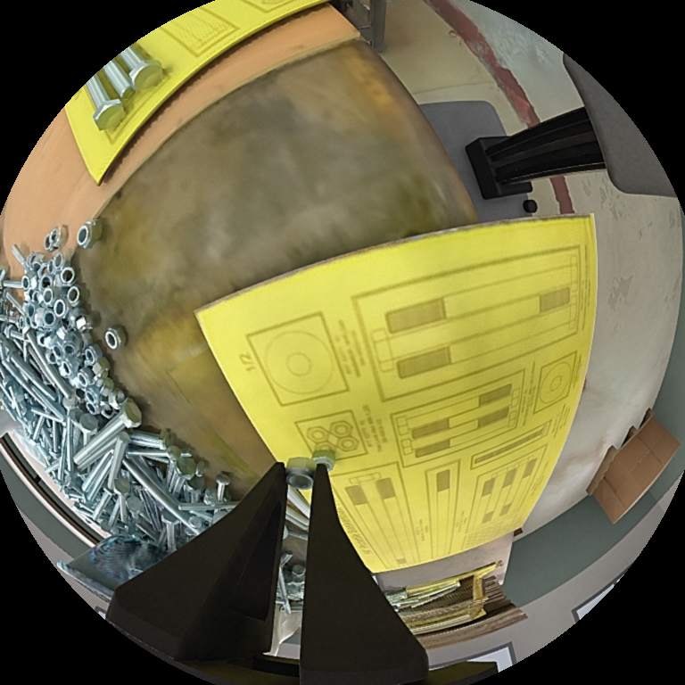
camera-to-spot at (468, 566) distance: 0.31 metres.
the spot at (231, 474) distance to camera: 0.16 metres.
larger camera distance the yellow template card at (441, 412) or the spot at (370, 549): The spot at (370, 549).
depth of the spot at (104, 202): 0.08 metres.
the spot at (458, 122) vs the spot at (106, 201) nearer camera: The spot at (106, 201).
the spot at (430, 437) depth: 0.13 metres.
